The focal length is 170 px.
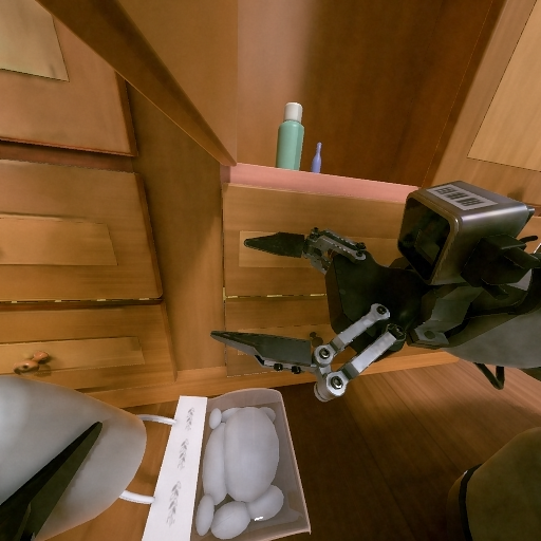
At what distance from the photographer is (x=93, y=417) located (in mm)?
88

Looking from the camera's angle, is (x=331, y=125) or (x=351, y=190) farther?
(x=331, y=125)

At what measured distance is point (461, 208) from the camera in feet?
0.237

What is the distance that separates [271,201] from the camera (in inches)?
10.32

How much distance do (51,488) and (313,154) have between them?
0.976m

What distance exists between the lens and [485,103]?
264 millimetres

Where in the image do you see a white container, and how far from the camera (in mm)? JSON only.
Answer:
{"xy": [224, 461], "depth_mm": 287}

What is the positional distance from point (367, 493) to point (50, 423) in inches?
19.88

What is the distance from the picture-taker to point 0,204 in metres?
0.206

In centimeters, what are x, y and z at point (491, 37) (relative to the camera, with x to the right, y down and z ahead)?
(30.9, -32.5, 23.3)

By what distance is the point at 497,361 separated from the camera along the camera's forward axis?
10.7cm

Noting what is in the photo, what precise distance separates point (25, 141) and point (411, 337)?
43.0cm

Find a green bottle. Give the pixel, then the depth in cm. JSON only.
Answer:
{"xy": [293, 131], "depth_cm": 38.2}

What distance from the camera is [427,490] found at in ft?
1.049

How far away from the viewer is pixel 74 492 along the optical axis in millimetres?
78

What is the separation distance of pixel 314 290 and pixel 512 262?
0.927 feet

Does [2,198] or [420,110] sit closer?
[2,198]

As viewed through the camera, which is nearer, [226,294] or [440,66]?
[226,294]

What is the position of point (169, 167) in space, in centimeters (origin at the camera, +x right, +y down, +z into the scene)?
(-14.5, -14.8, 24.0)
